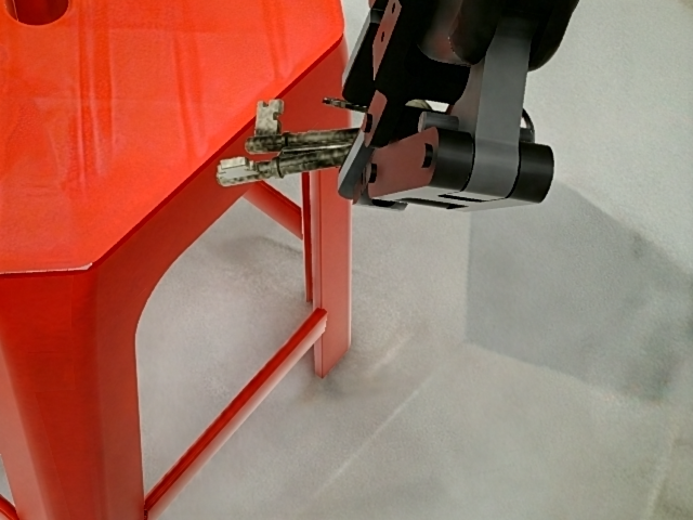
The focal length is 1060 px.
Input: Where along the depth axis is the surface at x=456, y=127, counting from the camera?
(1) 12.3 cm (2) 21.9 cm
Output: 2
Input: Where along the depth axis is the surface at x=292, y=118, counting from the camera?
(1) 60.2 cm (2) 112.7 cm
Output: 1
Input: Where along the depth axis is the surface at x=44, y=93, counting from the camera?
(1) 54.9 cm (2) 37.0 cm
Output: 1
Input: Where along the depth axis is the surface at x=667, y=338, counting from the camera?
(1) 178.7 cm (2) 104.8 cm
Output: 2
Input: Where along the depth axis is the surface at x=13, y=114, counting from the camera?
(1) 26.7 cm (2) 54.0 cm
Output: 2
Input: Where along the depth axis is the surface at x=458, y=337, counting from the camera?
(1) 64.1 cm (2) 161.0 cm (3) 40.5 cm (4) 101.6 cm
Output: 4
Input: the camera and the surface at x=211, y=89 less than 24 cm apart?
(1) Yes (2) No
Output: 2
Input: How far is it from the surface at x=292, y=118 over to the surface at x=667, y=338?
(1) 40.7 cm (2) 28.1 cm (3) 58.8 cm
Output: 3
